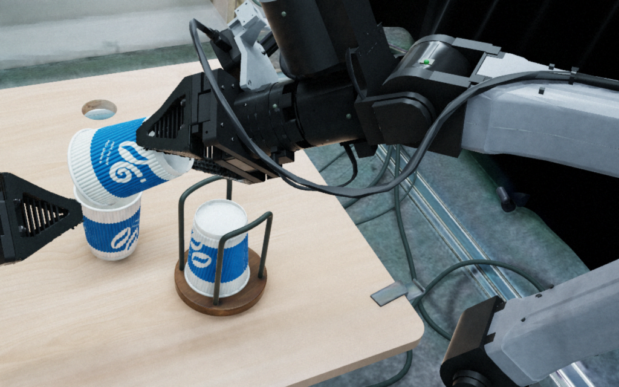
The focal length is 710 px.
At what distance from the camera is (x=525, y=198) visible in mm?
1808

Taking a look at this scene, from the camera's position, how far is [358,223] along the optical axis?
1768 mm

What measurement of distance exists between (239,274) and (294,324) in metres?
0.084

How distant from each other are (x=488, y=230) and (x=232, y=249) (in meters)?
1.195

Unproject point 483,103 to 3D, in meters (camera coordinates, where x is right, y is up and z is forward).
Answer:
(0.115, 0.059, 0.466)

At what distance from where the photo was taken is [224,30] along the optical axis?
62.0cm

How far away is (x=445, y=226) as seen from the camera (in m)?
1.767

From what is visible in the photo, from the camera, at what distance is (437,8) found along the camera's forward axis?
7.217 feet

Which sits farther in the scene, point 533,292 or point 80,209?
point 533,292

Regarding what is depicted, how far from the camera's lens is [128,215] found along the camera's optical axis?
0.784 meters

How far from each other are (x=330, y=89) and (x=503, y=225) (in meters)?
1.406

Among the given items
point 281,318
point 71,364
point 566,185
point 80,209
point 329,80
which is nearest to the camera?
point 329,80

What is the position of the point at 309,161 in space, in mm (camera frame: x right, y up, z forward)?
(0, 46, 1011)

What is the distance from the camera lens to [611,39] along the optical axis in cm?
151.4

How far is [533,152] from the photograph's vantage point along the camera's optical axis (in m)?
0.479

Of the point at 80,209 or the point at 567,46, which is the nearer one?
the point at 80,209

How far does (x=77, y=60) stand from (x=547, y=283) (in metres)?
1.468
